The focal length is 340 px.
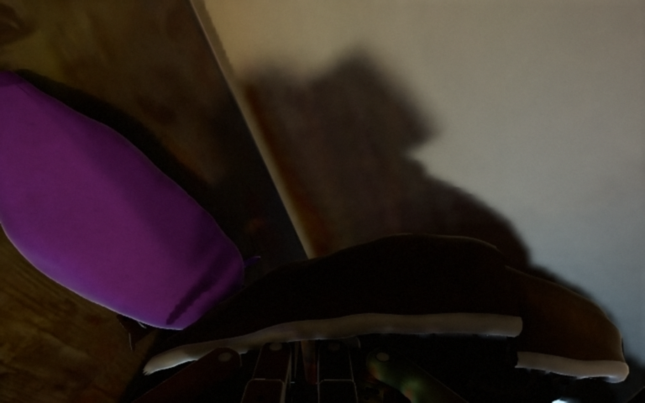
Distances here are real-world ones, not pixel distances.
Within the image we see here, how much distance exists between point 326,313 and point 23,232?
0.15m

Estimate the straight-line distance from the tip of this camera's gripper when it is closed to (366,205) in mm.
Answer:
144

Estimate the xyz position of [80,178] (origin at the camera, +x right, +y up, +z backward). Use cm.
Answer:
(-11.9, 1.1, -16.8)

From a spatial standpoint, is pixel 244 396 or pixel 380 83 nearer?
pixel 244 396

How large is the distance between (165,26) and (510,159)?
225mm

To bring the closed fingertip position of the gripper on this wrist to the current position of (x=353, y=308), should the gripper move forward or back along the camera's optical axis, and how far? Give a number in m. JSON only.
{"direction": "back", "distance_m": 0.051}

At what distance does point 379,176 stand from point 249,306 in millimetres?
148

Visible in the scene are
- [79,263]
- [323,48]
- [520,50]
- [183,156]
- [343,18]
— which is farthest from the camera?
[183,156]

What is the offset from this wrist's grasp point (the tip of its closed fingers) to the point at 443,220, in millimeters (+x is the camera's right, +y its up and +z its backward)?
(99, 46, -76)

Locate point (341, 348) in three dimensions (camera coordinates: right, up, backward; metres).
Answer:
(0.007, -0.057, -0.134)

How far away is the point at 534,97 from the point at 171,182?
0.21 metres

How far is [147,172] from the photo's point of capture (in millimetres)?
201

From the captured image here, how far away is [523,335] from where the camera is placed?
0.12m

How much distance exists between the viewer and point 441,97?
19.1cm

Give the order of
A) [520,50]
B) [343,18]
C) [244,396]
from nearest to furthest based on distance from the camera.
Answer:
[244,396] < [520,50] < [343,18]

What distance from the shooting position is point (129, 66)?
20.8 cm

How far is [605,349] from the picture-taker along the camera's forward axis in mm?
130

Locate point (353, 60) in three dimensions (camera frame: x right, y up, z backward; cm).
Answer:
(1.9, 8.7, -21.0)

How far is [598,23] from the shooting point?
13.1cm

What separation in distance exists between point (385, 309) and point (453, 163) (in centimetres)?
12.7

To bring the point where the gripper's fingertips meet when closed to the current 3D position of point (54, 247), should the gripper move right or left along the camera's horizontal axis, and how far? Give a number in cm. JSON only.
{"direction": "left", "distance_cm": 12.4}

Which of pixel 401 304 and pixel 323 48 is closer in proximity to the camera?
pixel 401 304

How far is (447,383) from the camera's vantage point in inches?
16.37

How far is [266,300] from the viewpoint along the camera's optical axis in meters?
0.16

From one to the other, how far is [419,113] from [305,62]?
87mm

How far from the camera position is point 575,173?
174 millimetres

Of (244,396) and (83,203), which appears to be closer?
(244,396)
